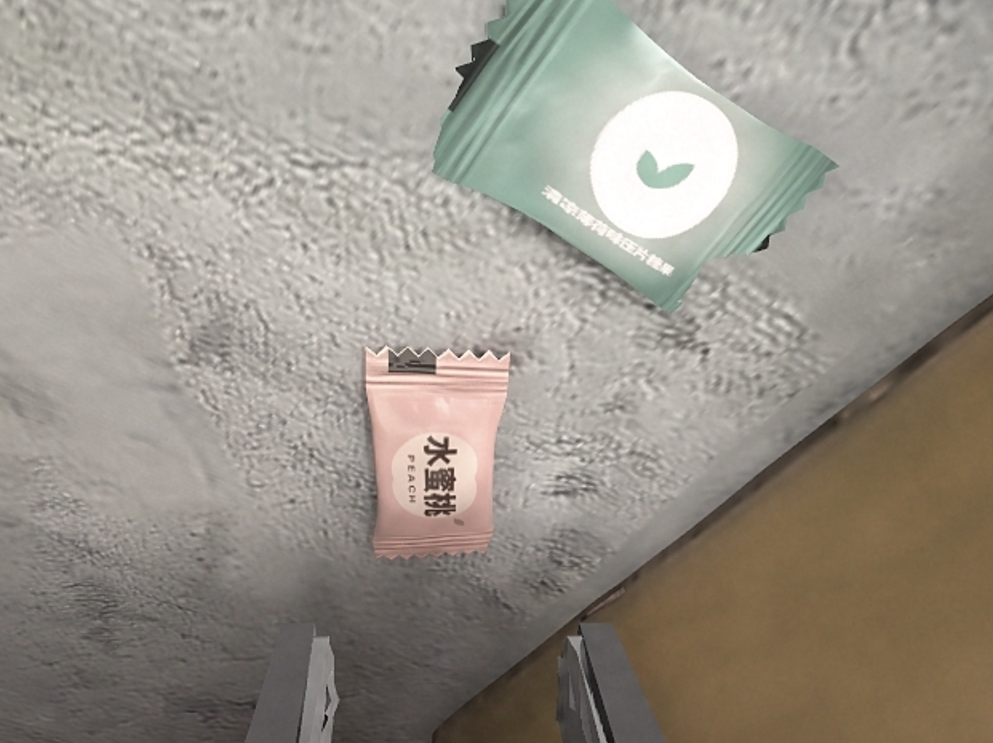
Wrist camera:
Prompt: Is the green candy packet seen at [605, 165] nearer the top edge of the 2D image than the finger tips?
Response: yes

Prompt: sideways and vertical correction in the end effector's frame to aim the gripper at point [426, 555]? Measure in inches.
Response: 0.1 in left, 0.5 in down

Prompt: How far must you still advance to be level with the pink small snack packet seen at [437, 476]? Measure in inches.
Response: 1.2 in

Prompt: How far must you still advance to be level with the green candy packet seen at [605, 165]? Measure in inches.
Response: 0.8 in

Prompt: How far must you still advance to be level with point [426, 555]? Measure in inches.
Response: 1.5 in

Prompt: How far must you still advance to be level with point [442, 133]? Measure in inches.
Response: 0.9 in

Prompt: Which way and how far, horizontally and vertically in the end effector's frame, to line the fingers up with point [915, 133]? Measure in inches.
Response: 2.3 in right, 2.7 in up

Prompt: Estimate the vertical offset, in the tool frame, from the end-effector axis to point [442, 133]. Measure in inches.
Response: 2.7 in up

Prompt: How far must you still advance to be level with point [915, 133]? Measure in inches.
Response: 0.9 in

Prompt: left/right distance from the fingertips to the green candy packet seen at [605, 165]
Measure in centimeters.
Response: 1.9 cm right

